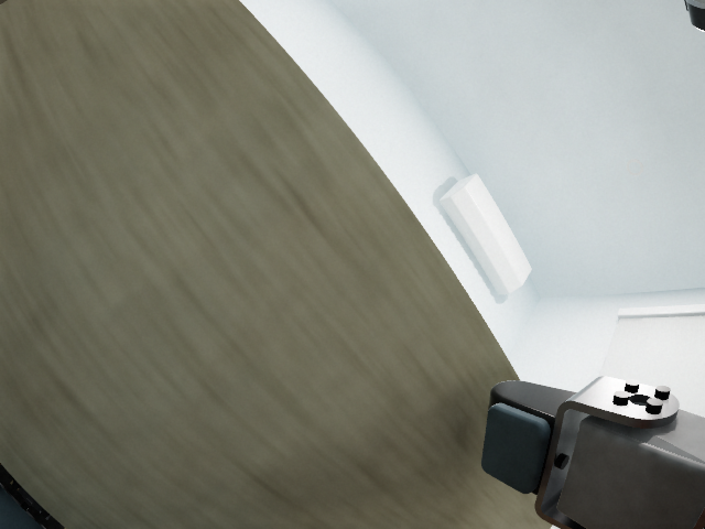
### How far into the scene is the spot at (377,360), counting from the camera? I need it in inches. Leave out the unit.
3.3

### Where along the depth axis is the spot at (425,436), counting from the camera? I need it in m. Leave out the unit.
0.087

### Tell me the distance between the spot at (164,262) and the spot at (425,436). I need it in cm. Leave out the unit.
8.4

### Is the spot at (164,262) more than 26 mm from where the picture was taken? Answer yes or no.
Yes.

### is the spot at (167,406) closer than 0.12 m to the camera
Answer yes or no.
Yes.

